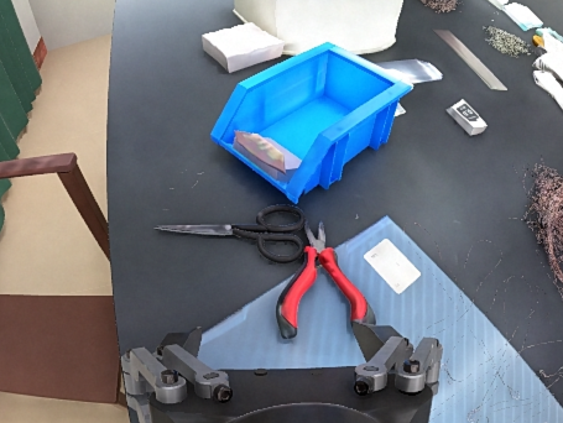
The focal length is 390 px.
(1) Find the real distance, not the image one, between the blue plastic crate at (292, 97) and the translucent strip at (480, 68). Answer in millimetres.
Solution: ~385 mm
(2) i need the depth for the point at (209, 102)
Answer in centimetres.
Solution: ~49.2 cm
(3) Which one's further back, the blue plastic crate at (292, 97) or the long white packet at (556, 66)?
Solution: the long white packet
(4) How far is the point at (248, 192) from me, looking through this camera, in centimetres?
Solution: ~39.8 cm
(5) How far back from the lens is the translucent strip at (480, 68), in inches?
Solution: ~23.4 in
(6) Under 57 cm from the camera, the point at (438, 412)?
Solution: yes
